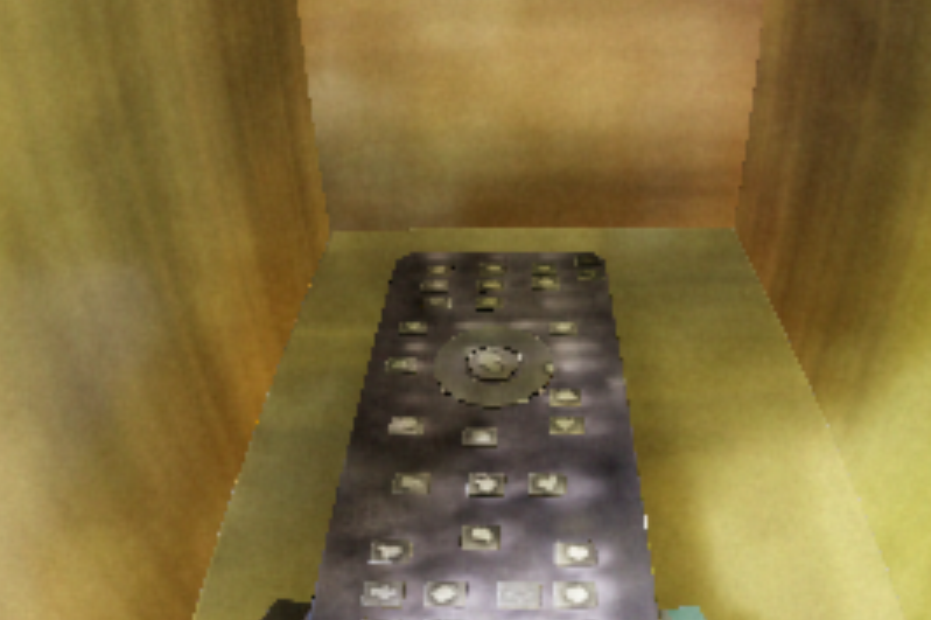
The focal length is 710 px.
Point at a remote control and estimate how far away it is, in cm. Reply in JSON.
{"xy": [474, 600], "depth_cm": 10.9}
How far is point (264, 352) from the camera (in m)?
0.20
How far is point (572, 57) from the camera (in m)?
0.24
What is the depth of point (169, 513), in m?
0.14
